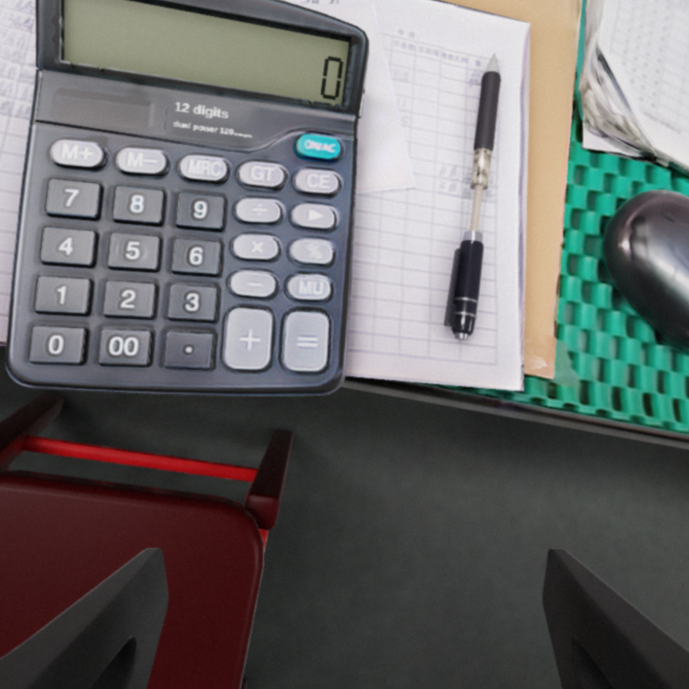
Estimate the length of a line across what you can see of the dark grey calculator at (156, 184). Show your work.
Actual span ≈ 12.1 cm
Opposite edges: (22, 175), (356, 199)
Apparent span = √((356 − 22)² + (199 − 175)²) = 335 px
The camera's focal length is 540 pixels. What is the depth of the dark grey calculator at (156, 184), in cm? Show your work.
Distance = focal length × actual span ÷ apparent span = 540 × 12.1 ÷ 335 = 19.5 cm
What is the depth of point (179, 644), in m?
0.46
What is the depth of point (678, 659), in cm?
7.2
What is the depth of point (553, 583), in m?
0.10
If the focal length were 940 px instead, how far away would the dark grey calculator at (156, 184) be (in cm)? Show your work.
Distance = focal length × actual span ÷ apparent span = 940 × 12.1 ÷ 335 = 34.0 cm
